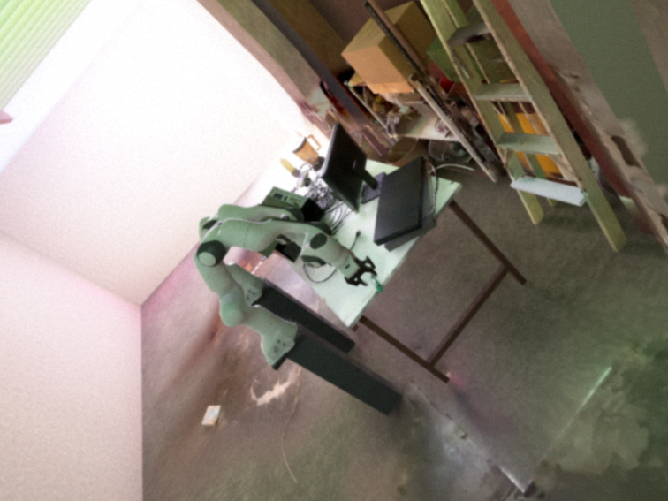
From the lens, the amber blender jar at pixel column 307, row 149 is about 9.7 ft away.
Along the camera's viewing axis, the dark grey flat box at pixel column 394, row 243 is 6.1 ft out.
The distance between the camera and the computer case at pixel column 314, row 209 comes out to 8.1 ft.
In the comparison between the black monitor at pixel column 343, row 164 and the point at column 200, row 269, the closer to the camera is the point at column 200, row 269.
